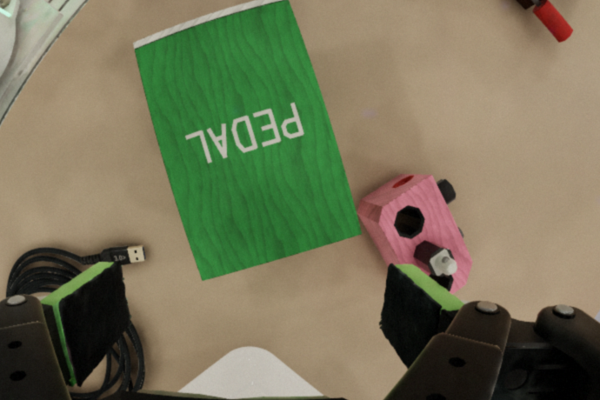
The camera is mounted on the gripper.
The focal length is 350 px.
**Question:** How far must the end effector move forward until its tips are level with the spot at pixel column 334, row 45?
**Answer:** Approximately 13.6 centimeters.

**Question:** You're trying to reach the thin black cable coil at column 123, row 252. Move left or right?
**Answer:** I'm going with left.

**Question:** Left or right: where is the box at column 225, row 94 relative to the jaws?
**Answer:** Easy: left.

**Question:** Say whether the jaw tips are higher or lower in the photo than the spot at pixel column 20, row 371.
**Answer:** In the photo, the jaw tips appear higher than the spot at pixel column 20, row 371.

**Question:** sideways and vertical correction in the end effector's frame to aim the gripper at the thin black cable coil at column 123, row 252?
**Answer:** Go 10.6 centimeters left and 2.4 centimeters down.

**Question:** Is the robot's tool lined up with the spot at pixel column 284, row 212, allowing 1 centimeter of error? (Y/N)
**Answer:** N

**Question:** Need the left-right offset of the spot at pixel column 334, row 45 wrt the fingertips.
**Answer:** 5.1 centimeters right, roughly.

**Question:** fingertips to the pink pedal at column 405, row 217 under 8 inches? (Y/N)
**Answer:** Y

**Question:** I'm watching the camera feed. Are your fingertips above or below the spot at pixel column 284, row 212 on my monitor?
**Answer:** In the picture, the fingertips are below the spot at pixel column 284, row 212.

